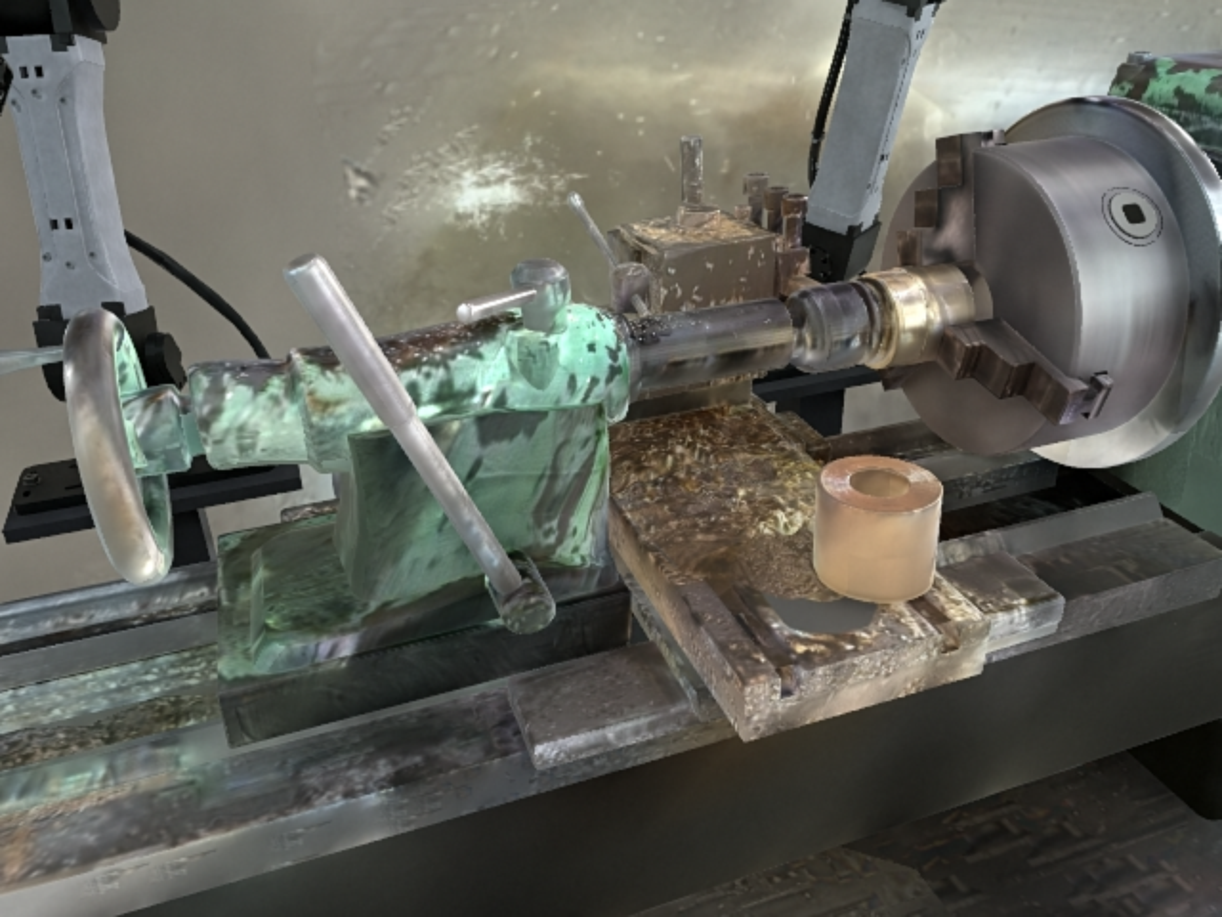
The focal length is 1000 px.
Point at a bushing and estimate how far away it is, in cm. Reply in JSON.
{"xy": [873, 516], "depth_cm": 42.0}
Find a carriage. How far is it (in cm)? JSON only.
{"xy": [772, 627], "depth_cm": 42.5}
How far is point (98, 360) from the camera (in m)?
0.389
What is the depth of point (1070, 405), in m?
0.495
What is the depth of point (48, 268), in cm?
72.9
